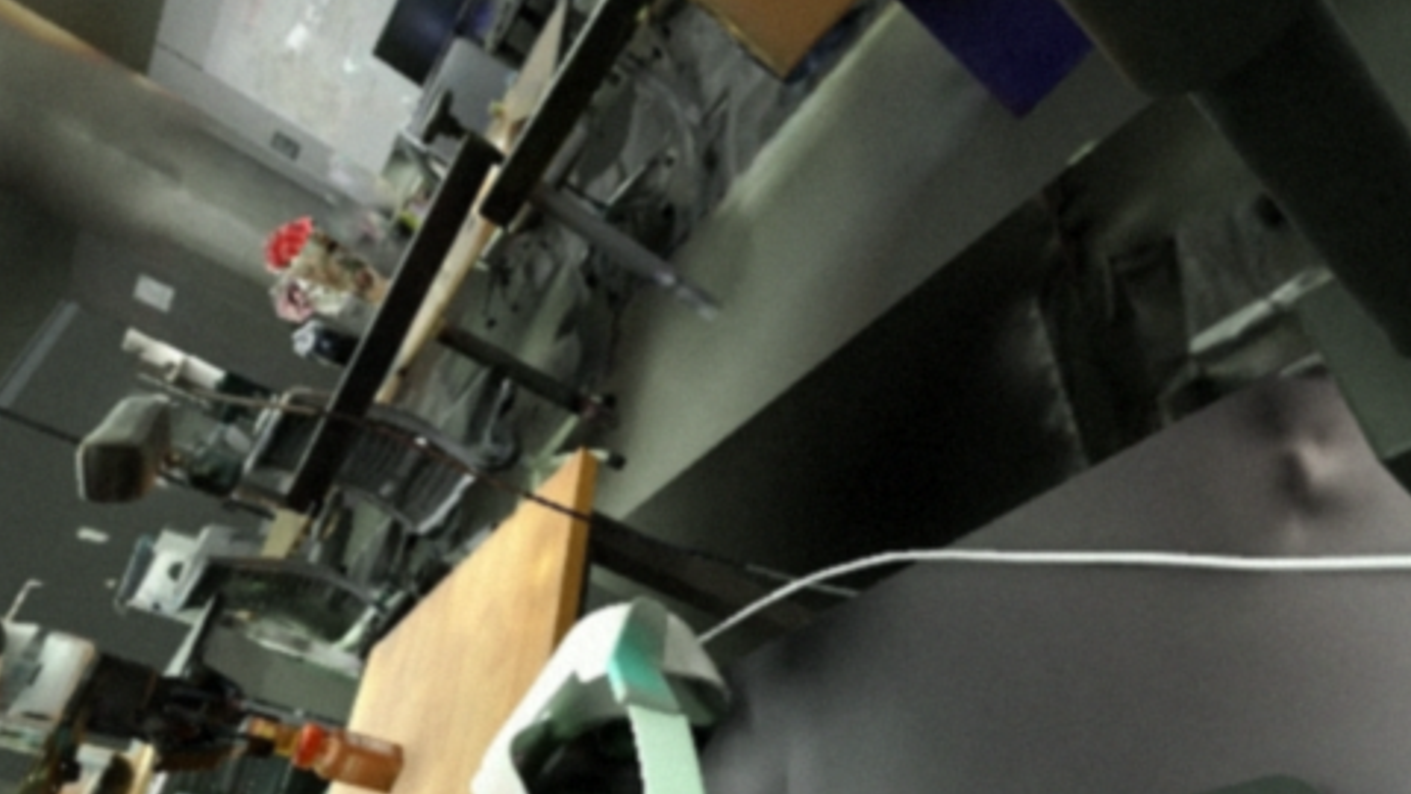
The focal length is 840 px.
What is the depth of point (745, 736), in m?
0.467
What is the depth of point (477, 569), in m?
0.983
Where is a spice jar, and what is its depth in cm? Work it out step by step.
Pixel: (374, 754)
Edge pixels: (320, 749), (399, 772)
Span in the image = √((399 − 320)² + (772 − 749)²) = 82 px
Real span ≈ 8.4 cm
Depth = focal length × real span / span in the image = 840 × 8.4 / 82 = 86.0 cm
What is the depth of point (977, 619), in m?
0.370
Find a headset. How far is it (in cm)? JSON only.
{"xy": [565, 757], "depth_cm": 48.8}
